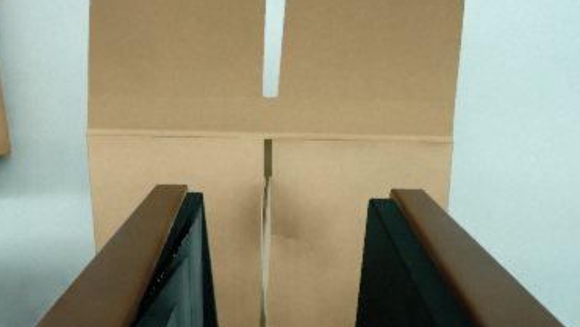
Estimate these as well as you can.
closest to lens, the surface at (350,83) or the surface at (530,163): the surface at (350,83)
nearer the camera, the surface at (557,149) or the surface at (244,299): the surface at (244,299)
the surface at (14,201) distance to camera: 20.6 centimetres
spatial distance the surface at (557,149) to the surface at (244,299): 15.5 centimetres
